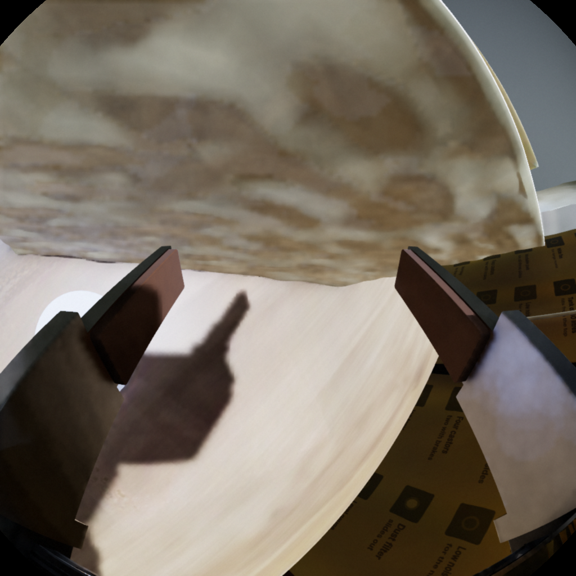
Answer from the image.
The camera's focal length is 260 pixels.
### How big a vertical shift, in the end effector's frame, aims the gripper at pixel (232, 307) (cm)? Number only. Use signs: + is down.
7.4

### Pixel (343, 230) is the target. How far do I shift sideways and vertically to align (cm)? Number only. Use signs: + is left and down.
(-2.3, -0.4)

### How close are the fingertips to pixel (320, 328), distance-wise (cm)? Number only.
16.6

### How far must I translate sideways so my jaws align with pixel (232, 307) (cm)? Number only. Positive means left.
4.3

### 7 centimetres forward along the gripper axis — would that still leave it short of pixel (343, 230)? Write 1 for yes and 0 for no.
0

